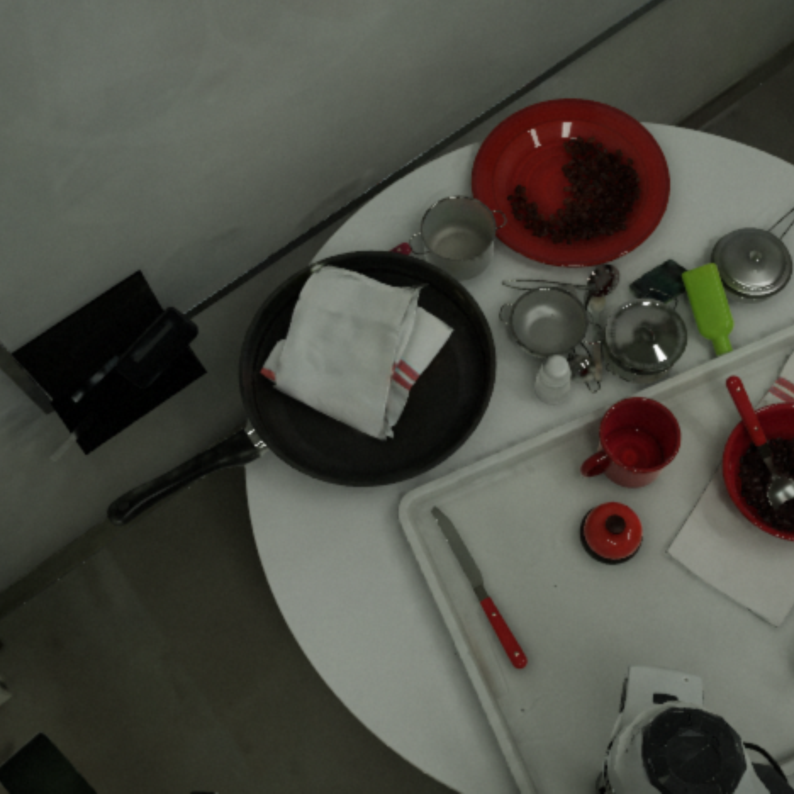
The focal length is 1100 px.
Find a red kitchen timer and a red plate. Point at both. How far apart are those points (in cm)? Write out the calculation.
Red kitchen timer: pixel (601, 525), depth: about 124.3 cm
Red plate: pixel (533, 131), depth: about 149.3 cm
Offset across the image: about 50.5 cm
Depth offset = 149.3 - 124.3 = 25.0 cm
Distance = sqrt(offset across the image^2 + depth offset^2) = sqrt(50.5^2 + 25.0^2) = 56.3 cm
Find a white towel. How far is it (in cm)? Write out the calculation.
Location: (374, 326)
Edge pixels: (324, 413), (389, 285)
Apparent size = sqrt((389 - 324)^2 + (413 - 285)^2) = 144 px
Physical size: about 17.8 cm
Distance from the camera = focal length * physical size / apparent size = 1100 * 17.8 / 144 = 136.0 cm
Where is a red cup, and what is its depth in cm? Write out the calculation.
Location: (621, 448)
Edge pixels: (617, 484), (656, 400)
Apparent size = sqrt((656 - 617)^2 + (484 - 400)^2) = 93 px
Physical size: about 11.2 cm
Distance from the camera = focal length * physical size / apparent size = 1100 * 11.2 / 93 = 132.5 cm
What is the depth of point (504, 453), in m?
1.299
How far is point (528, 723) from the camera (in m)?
1.201
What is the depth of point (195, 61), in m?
1.231
